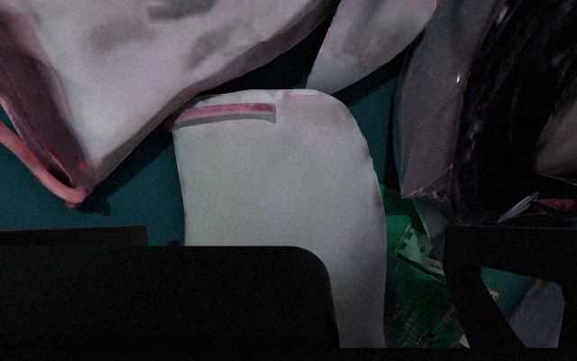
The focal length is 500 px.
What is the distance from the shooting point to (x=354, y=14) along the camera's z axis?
17.0 centimetres

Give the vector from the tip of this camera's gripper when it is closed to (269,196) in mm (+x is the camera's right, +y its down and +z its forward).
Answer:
(-9, -14, 23)

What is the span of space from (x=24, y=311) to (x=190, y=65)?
10.0cm

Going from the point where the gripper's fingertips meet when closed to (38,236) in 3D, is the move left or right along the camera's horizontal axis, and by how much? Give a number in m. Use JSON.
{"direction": "left", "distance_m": 0.047}

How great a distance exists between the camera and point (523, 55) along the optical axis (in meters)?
0.188

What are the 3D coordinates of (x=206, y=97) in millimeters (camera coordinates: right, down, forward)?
(-27, -27, 166)

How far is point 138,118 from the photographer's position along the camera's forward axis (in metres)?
0.153

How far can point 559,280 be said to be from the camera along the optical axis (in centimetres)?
9.1

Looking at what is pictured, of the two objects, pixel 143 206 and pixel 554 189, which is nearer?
pixel 143 206

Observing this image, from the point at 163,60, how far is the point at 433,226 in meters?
0.135

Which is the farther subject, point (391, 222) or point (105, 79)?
point (391, 222)

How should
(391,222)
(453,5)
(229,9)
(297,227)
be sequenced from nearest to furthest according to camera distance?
(229,9)
(297,227)
(453,5)
(391,222)

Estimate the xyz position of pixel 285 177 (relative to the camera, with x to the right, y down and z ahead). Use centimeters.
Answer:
(-0.1, -0.1, 17.7)

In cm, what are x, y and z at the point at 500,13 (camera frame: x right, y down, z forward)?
(7.5, -5.9, 17.7)

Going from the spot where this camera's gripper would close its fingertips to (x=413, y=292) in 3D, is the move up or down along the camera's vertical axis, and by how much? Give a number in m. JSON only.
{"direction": "down", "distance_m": 0.034}

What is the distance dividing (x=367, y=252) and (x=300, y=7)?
0.083m

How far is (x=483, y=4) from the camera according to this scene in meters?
0.187

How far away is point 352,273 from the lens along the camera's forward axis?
0.560 feet

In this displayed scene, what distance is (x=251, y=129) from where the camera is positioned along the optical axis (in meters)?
0.171

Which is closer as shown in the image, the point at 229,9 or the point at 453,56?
the point at 229,9

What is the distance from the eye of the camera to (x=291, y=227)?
17.5cm

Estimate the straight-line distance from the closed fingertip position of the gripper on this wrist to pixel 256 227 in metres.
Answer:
0.025

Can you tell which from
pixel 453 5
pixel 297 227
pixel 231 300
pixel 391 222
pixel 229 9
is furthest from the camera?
pixel 391 222

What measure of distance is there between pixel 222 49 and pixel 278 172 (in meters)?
0.049

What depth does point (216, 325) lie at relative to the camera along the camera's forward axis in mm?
53

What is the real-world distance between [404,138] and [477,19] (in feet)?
0.168

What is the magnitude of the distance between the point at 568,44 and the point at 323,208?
115mm
